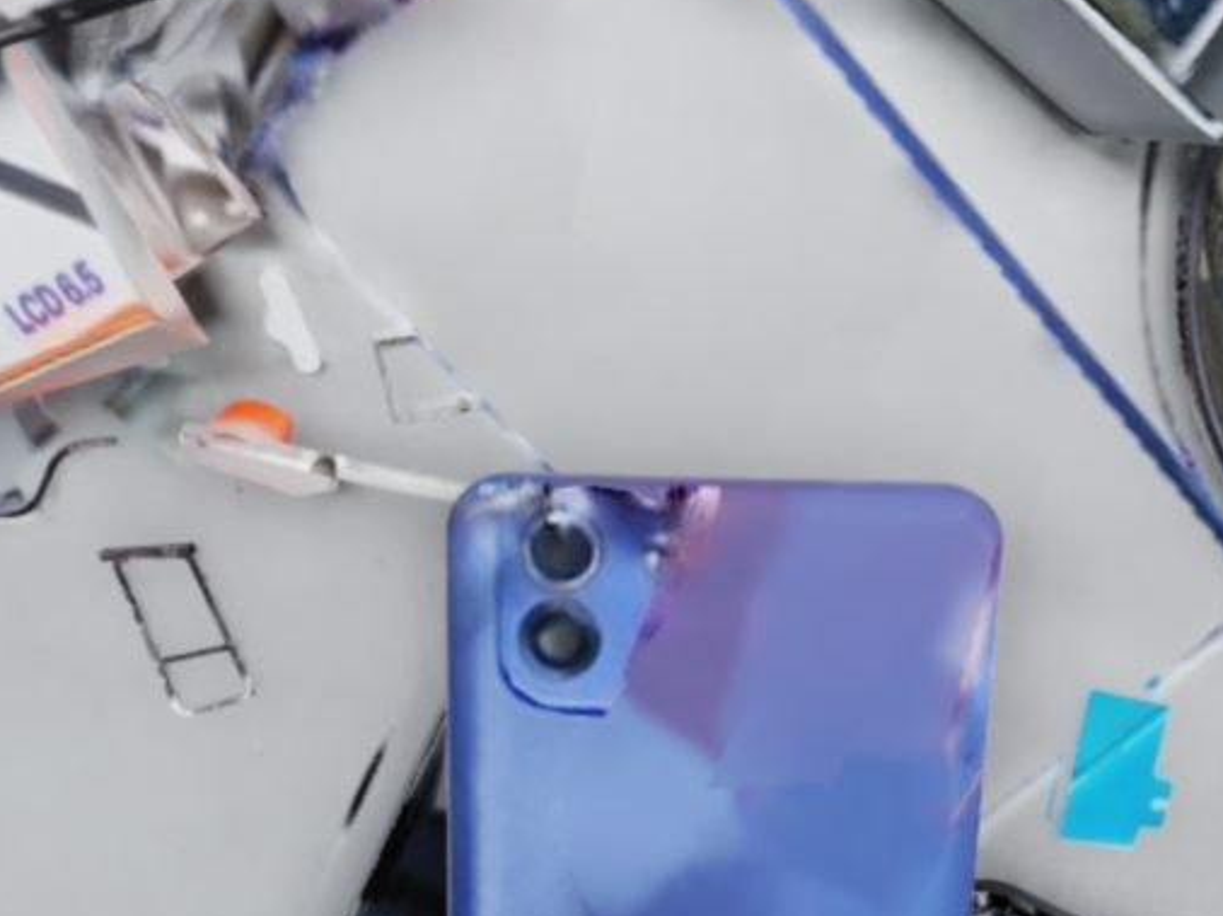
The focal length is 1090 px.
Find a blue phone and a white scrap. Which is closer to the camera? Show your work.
Blue phone: at (723, 697), depth ~ 14.7 cm
White scrap: at (291, 332), depth ~ 17.3 cm
Compare the depths: 14.7 < 17.3
Closer: blue phone
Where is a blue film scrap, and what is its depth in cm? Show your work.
Position in the image: (1098, 798)
Edge pixels: (1075, 763), (1172, 785)
Size in the image = sqrt((1172 - 1075)**2 + (785 - 763)**2) = 99 px
Real size ~ 1.9 cm
Distance = focal length * real size / size in the image = 1090 * 1.9 / 99 = 20.9 cm
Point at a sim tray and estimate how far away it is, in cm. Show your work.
Position in the image: (180, 549)
Edge pixels: (145, 546), (212, 708)
Size in the image = sqrt((212 - 145)**2 + (708 - 546)**2) = 175 px
Real size ~ 3.1 cm
Distance = focal length * real size / size in the image = 1090 * 3.1 / 175 = 19.3 cm
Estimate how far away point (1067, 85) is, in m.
0.153
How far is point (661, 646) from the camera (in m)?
0.146
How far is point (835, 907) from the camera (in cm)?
15.3
